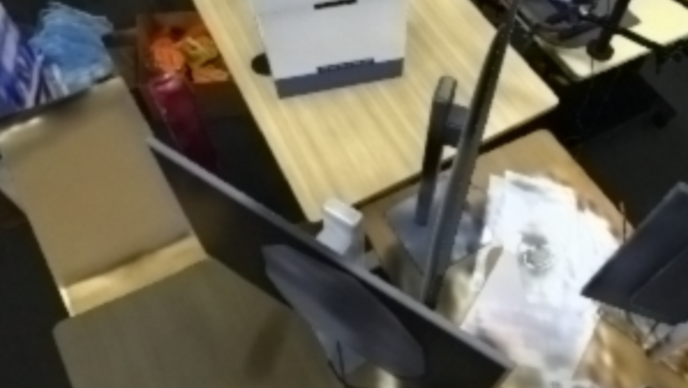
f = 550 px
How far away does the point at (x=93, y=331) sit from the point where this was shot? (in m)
1.18 meters
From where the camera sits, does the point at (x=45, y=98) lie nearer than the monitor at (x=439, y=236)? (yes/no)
No
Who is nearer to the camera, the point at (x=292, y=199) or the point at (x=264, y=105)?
The point at (x=264, y=105)
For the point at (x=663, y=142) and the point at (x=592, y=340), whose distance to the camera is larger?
The point at (x=663, y=142)
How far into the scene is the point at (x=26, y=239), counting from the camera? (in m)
2.20 meters
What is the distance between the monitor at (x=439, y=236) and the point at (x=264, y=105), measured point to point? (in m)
0.81 meters
